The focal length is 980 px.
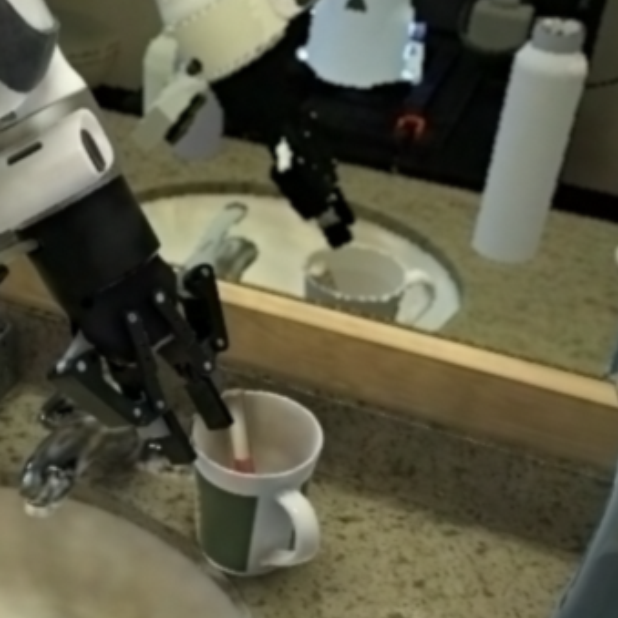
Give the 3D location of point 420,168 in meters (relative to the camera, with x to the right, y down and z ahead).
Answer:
(0.073, -0.091, 0.670)

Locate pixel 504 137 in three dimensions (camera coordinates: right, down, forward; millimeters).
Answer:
(122, -106, 642)

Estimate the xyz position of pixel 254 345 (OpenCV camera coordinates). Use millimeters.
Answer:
(-43, 29, 767)

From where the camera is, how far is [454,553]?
2.441ft

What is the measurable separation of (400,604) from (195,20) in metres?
0.427

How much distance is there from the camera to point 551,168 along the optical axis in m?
0.642

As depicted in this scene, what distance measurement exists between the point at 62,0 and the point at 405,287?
31.0 centimetres

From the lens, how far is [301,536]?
62.4 centimetres

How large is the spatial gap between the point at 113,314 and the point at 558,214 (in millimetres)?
292

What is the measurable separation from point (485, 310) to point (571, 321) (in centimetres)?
5.8

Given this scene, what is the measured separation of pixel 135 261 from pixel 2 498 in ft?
1.028

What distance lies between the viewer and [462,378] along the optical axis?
0.720 m

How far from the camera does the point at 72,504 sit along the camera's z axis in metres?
0.777

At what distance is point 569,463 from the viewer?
2.373ft

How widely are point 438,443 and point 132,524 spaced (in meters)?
0.249

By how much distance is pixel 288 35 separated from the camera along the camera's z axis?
65.4cm

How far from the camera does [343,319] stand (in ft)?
2.423

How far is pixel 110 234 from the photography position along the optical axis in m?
0.568
